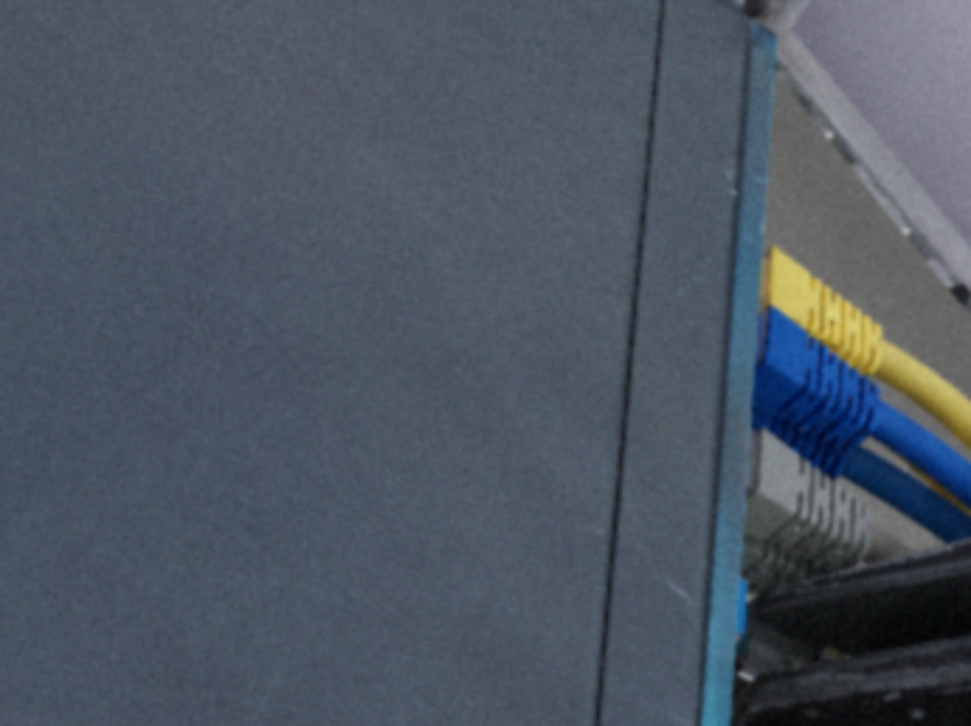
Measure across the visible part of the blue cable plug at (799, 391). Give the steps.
True size ≈ 1.3 cm
Edges: (778, 419), (829, 352)
Size in the image = √((829 − 778)² + (419 − 352)²) = 84 px
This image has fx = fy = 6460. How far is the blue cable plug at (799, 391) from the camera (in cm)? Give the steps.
Distance = focal length × true size ÷ size in the image = 6460 × 1.3 ÷ 84 = 100.0 cm
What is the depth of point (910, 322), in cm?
145.5
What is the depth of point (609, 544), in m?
0.895
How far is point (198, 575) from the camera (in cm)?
84.5
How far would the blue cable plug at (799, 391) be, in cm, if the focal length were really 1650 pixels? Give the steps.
Distance = focal length × true size ÷ size in the image = 1650 × 1.3 ÷ 84 = 25.5 cm
